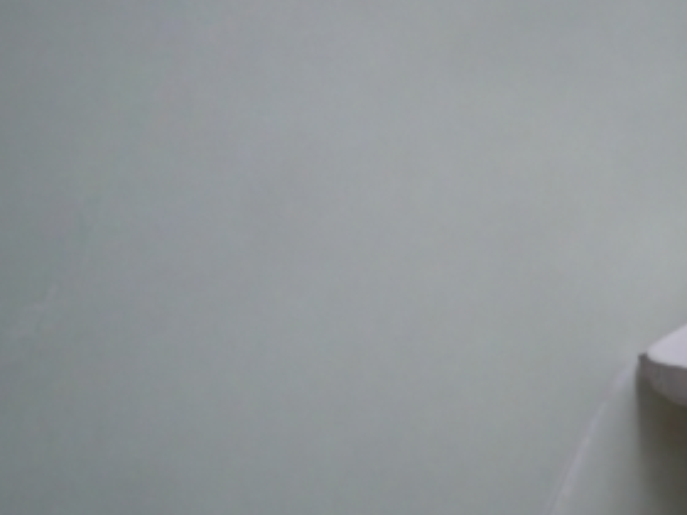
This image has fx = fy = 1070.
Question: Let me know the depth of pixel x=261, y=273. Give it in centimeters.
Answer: 64.5

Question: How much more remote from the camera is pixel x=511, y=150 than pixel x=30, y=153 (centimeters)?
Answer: 18.6

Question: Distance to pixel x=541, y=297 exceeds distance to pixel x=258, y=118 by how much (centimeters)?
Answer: 13.7

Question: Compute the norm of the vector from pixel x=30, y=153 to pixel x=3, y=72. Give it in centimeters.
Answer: 4.0

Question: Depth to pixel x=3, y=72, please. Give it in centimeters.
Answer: 56.1

